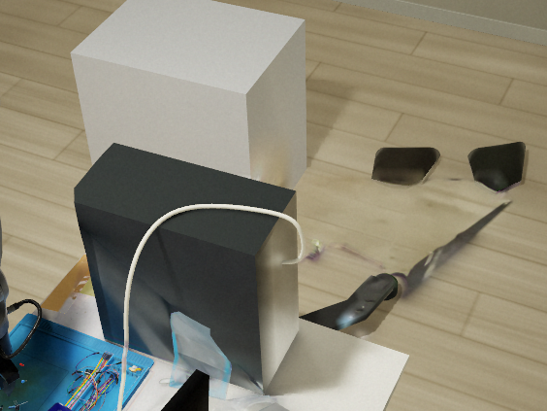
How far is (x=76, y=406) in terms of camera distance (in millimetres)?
1752

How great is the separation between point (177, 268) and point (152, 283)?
81 millimetres

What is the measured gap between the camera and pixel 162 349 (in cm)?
180.9

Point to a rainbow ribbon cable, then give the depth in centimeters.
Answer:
(105, 358), 183.3 centimeters

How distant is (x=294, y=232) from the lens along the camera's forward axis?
169.3cm

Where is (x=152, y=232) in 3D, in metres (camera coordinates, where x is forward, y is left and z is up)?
(1.600, 0.199, -0.045)

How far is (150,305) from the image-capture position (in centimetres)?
173.6

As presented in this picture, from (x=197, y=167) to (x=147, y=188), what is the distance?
0.098 metres

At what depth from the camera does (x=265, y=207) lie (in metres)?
1.614

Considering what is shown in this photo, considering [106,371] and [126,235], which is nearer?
[126,235]

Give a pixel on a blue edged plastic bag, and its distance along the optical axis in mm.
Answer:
(187,342), 1748 mm

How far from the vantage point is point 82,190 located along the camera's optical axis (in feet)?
5.441

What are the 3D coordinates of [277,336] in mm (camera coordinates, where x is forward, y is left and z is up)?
(1758, -8, -237)

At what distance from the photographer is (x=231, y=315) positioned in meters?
1.653

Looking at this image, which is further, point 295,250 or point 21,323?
point 21,323

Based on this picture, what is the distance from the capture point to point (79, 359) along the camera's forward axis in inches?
72.42

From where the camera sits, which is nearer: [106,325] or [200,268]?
[200,268]

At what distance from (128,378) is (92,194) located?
375mm

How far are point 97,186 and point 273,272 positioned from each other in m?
0.337
